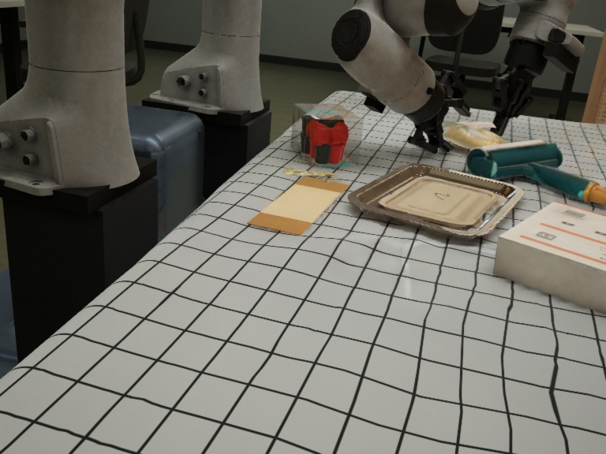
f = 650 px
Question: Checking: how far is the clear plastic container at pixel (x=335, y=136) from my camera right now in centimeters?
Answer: 99.6 cm

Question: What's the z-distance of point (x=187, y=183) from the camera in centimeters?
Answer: 111.5 cm

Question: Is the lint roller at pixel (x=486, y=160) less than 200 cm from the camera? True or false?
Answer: true

